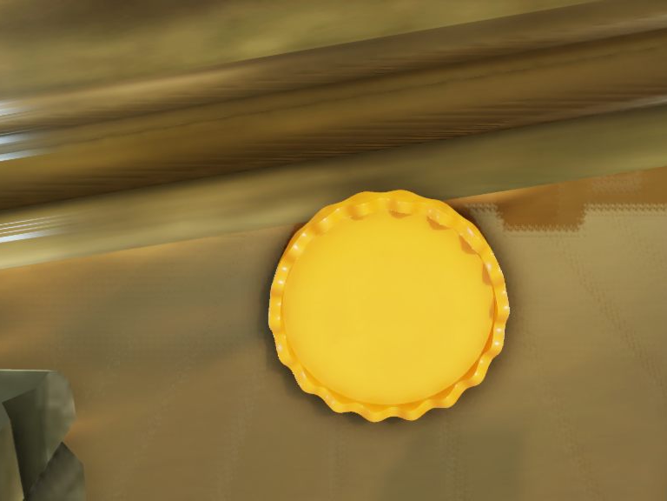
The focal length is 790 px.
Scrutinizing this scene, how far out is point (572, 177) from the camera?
0.104 metres

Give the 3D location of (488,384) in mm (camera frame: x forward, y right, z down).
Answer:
(114, 23, 19)

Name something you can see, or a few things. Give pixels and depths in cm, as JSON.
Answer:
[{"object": "scalloped disc", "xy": [396, 291], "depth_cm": 10.5}]

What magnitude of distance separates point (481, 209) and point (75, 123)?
0.056m

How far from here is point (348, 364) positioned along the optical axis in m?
0.109

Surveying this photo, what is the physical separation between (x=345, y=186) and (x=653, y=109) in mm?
43

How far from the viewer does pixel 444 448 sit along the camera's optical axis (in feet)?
0.387

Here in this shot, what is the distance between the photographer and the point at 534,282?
0.356 ft

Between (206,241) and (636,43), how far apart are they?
0.206ft

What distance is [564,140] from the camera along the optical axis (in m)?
0.105

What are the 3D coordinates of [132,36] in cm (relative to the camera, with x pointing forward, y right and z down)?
(10.8, -2.7, -2.9)

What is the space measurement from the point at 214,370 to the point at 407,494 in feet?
0.116

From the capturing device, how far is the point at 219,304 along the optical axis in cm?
11.2

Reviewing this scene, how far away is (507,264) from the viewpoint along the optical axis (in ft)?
0.354

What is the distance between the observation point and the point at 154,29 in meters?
0.108
